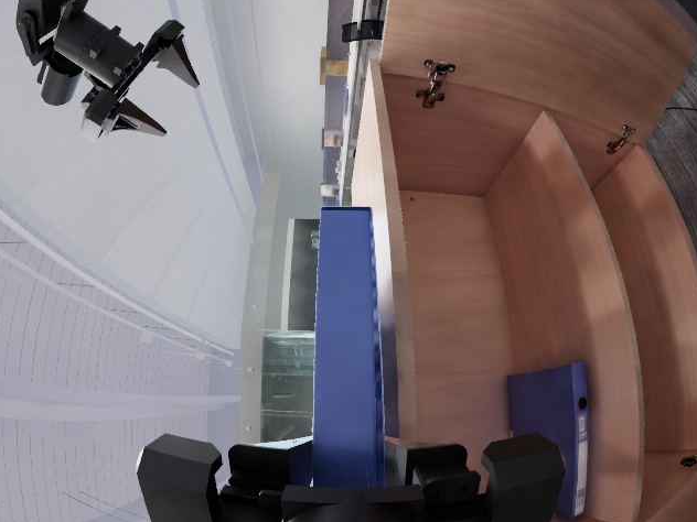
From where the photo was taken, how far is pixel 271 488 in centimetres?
10.3

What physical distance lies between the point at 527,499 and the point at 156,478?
148 mm

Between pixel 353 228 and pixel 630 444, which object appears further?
pixel 630 444

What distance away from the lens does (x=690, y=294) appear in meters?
0.401

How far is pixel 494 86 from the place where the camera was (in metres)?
0.499

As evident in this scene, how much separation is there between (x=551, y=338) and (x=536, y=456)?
58.0 centimetres

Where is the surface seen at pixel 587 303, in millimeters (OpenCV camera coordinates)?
(445, 79, 441)

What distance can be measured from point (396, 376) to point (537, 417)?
47.4 cm

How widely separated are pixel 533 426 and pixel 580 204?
471 millimetres

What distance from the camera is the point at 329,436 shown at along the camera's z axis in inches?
5.82

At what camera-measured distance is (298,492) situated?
0.083 metres

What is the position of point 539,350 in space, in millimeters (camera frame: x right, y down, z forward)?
(433, 203, 573)

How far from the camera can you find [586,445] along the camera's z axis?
362 millimetres

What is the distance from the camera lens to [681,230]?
437 mm

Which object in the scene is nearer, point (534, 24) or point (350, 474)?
point (350, 474)

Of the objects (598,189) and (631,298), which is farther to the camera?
(598,189)

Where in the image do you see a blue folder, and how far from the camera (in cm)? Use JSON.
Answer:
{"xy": [364, 464], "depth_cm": 14.1}

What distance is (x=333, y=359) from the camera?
169 millimetres
